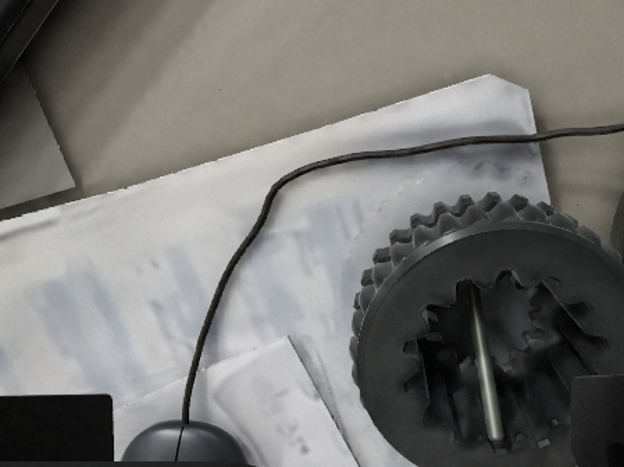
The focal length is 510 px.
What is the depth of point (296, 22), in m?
0.177
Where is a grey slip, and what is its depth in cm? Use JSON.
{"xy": [17, 121], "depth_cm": 18.5}
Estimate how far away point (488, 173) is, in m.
0.181
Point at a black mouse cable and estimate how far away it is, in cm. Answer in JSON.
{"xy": [567, 132], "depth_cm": 17.0}
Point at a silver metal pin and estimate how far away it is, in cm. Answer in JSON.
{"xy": [473, 312], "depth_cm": 17.9}
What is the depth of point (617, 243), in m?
0.184
